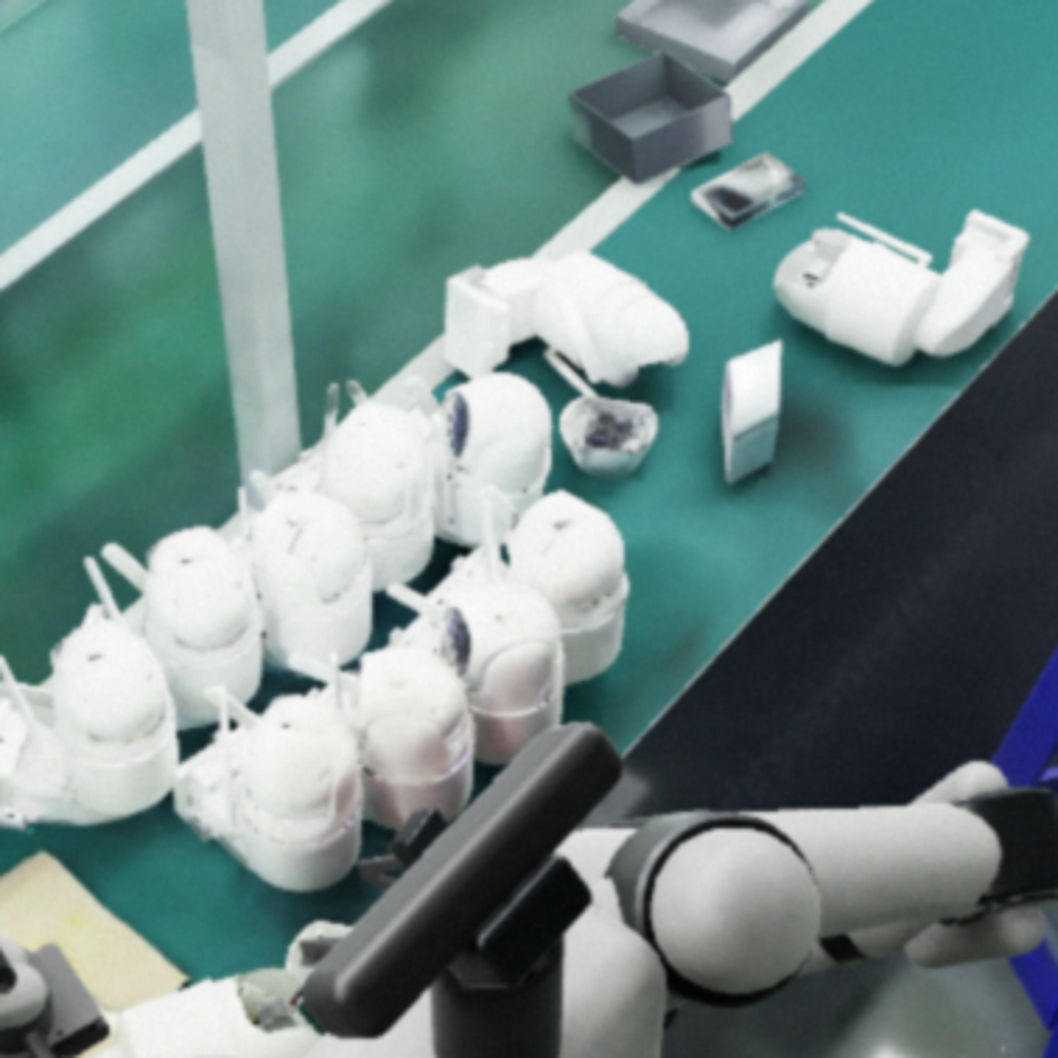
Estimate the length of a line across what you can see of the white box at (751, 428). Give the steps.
Physical span ≈ 11.2 cm
Opposite edges: (751, 352), (751, 473)
Apparent span = 473 - 352 = 121 px
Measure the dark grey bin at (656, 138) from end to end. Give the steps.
Physical span ≈ 14.9 cm
Opposite edges: (585, 147), (718, 87)
Apparent span = √((718 - 585)² + (147 - 87)²) = 146 px
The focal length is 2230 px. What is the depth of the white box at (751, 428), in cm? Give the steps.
Depth = focal length · physical span / apparent span = 2230 · 11.2 / 121 = 206.4 cm
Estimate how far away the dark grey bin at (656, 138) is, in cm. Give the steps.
Depth = focal length · physical span / apparent span = 2230 · 14.9 / 146 = 227.6 cm
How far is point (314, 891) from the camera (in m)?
1.791
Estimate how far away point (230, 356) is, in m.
1.920
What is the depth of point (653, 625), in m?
1.943
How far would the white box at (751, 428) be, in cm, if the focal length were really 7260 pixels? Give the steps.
Depth = focal length · physical span / apparent span = 7260 · 11.2 / 121 = 672.0 cm
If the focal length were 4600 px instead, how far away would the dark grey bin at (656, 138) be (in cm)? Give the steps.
Depth = focal length · physical span / apparent span = 4600 · 14.9 / 146 = 469.5 cm
